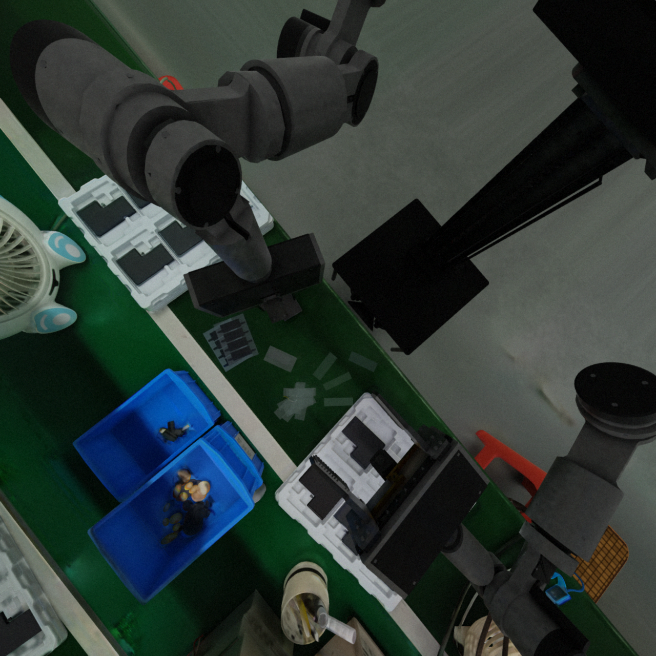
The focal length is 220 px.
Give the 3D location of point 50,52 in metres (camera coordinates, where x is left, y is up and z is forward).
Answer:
(0.128, 0.128, 0.102)

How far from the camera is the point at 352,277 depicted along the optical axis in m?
0.933

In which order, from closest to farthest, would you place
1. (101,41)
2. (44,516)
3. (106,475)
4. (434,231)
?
1. (106,475)
2. (44,516)
3. (101,41)
4. (434,231)

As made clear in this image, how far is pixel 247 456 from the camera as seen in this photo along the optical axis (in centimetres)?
39.8

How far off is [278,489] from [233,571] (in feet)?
0.562

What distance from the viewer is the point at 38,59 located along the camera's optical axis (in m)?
0.103

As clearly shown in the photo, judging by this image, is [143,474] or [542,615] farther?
[143,474]

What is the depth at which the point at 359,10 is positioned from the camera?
0.251 m

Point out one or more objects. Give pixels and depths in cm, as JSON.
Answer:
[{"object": "blue bin", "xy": [139, 562], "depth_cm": 33.5}, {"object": "white tray", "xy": [166, 282], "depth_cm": 44.5}]

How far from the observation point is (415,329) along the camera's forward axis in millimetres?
932

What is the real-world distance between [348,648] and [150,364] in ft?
2.090

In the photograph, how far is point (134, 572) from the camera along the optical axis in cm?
32.3

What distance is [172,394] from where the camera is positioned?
0.452m

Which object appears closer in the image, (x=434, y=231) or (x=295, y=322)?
(x=295, y=322)

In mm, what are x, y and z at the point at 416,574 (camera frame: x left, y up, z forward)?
(-98, -270, 243)

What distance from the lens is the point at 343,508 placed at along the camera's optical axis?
0.449 metres

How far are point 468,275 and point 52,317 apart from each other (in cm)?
127.8

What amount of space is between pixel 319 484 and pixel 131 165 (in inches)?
20.89
